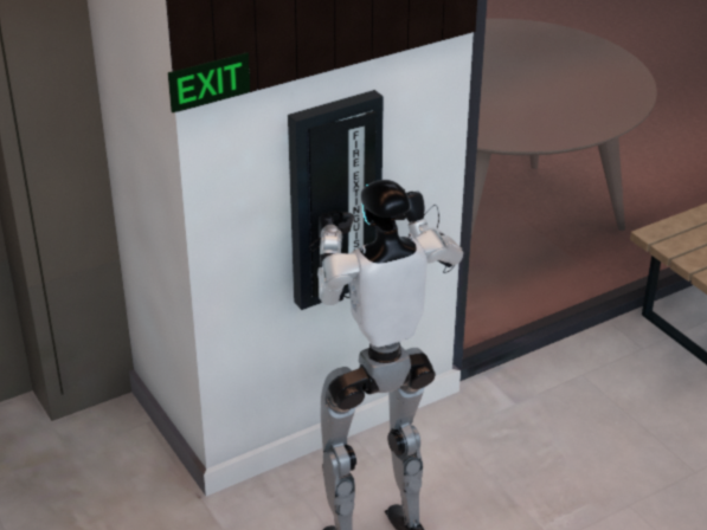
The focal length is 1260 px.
Q: depth of the surface at (647, 434) relative to the surface at (128, 33), how much more
A: 0.9 feet
B: 1.7 feet
C: 3.0 feet
D: 5.5 feet
A: C
Q: Depth-wise, the surface at (505, 421) or the surface at (313, 181): which comes first?
A: the surface at (313, 181)
B: the surface at (505, 421)
A: A
Q: Give me the depth of the surface at (347, 205).
A: 24.3 feet
B: 12.6 feet
C: 89.5 feet
D: 46.6 feet
A: B
Q: How far do you reckon the surface at (110, 79) is from the surface at (647, 434)?
A: 7.3 feet
B: 1.8 feet
C: 14.5 feet
D: 3.7 feet
A: A
